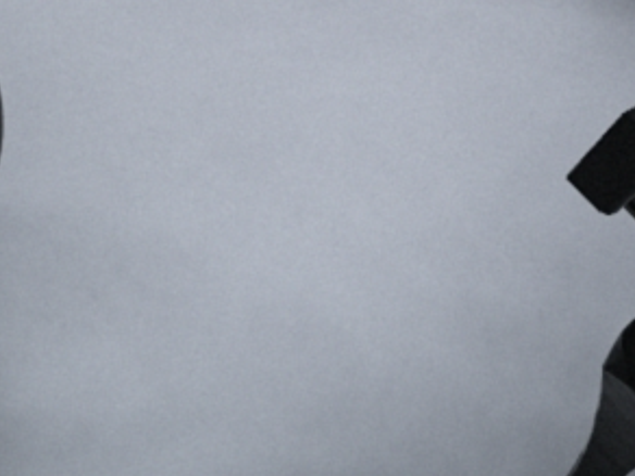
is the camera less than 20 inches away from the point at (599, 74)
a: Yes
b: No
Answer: a
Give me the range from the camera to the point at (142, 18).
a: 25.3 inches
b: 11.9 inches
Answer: b
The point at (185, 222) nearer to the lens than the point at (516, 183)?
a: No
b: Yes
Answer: b
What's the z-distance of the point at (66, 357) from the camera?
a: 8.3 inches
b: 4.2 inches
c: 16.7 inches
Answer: a
